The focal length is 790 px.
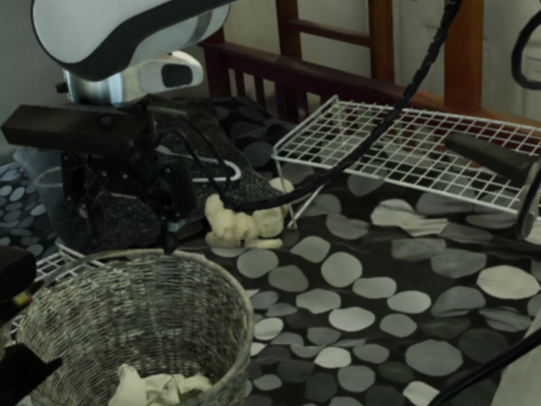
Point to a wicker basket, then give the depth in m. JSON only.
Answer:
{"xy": [228, 402], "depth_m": 0.867}

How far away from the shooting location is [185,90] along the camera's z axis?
8.453 ft

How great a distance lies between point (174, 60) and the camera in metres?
0.750

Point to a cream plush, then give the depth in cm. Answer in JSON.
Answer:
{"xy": [225, 231], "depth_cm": 153.8}

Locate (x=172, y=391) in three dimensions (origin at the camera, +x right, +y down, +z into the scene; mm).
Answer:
(-125, 241, 1003)

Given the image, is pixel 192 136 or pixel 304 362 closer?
pixel 304 362

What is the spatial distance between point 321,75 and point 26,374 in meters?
1.559

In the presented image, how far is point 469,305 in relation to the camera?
4.317 feet

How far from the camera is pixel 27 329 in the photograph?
92.1 cm

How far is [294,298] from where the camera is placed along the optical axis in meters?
1.395

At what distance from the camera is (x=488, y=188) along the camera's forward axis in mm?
1542

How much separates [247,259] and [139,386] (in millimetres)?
561

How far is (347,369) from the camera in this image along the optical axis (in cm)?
119.2

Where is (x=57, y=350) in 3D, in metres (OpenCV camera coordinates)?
(-0.267, 0.184, 0.982)

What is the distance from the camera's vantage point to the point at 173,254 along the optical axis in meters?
1.002

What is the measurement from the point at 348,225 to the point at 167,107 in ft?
2.049

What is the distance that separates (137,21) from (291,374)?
2.517 ft

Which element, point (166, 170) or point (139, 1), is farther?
point (166, 170)

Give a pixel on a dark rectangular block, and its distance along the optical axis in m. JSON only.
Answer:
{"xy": [517, 165], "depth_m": 1.267}
